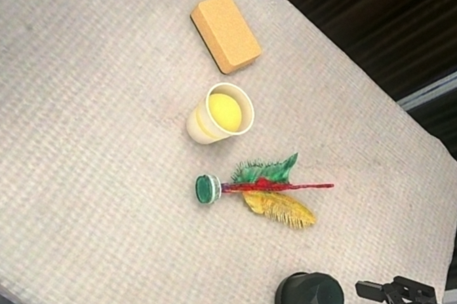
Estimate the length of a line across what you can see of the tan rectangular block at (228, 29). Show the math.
Real span ≈ 7.4 cm
Endpoints: (204, 44), (245, 21)
Span in pixels = √((245 − 204)² + (44 − 21)²) = 47 px
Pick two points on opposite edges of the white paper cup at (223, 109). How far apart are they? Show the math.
Real span ≈ 7.2 cm
Endpoints: (199, 114), (252, 104)
Span in pixels = √((252 − 199)² + (114 − 104)²) = 54 px
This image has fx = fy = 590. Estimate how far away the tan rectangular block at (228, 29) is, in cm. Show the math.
Depth = focal length × real span / span in pixels = 590 × 7.4 / 47 = 92.9 cm
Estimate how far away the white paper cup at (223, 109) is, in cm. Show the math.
Depth = focal length × real span / span in pixels = 590 × 7.2 / 54 = 78.7 cm
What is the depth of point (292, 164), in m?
0.848
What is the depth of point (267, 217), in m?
0.825
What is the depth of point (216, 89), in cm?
77.2
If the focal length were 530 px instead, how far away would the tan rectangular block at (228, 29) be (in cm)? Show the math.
Depth = focal length × real span / span in pixels = 530 × 7.4 / 47 = 83.4 cm
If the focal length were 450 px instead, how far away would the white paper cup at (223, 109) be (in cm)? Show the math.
Depth = focal length × real span / span in pixels = 450 × 7.2 / 54 = 60.0 cm
